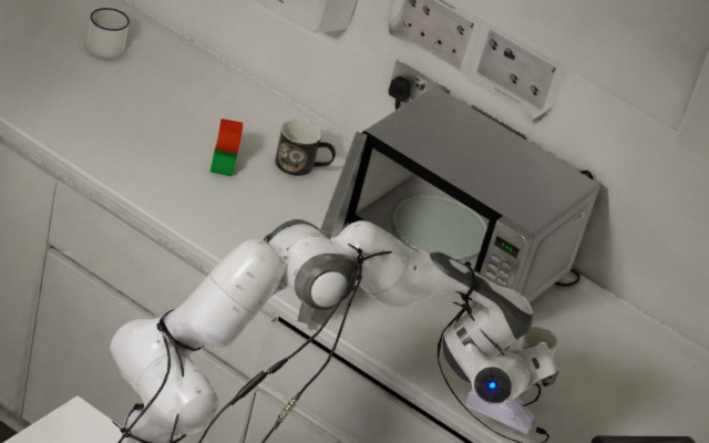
Question: Tell me the distance from the camera to the enamel mug located at column 104, row 26. (in feet) Tell me briefly.
Answer: About 16.6 feet.

Question: Determine the distance from the drawer located at column 113, row 261 to the red cube located at column 225, row 141. (in feet) Tell me briefly.
Answer: Roughly 1.2 feet.

Question: In three-dimensional space, how far apart are the enamel mug located at column 104, row 26 and the microwave located at column 394, row 164 in feet? Tell me briefly.
Answer: Looks like 2.7 feet.

Question: How far does the black mug located at column 299, row 143 lie from the point of view of this shot in feet? Tell me briefly.
Answer: I'd estimate 15.6 feet.

